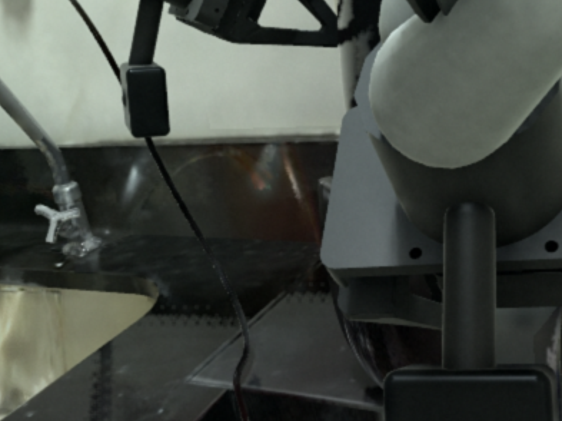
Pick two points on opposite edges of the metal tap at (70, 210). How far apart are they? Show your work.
Physical size ≈ 7.4 cm
Edge pixels: (63, 184), (84, 253)
Apparent size = √((84 - 63)² + (253 - 184)²) = 72 px
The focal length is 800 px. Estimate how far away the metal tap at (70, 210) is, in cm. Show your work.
Distance = focal length × physical size / apparent size = 800 × 7.4 / 72 = 82.2 cm
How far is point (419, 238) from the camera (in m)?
0.244
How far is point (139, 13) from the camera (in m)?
0.477
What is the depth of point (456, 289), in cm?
20.7
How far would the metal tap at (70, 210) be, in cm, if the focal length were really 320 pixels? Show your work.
Distance = focal length × physical size / apparent size = 320 × 7.4 / 72 = 32.9 cm
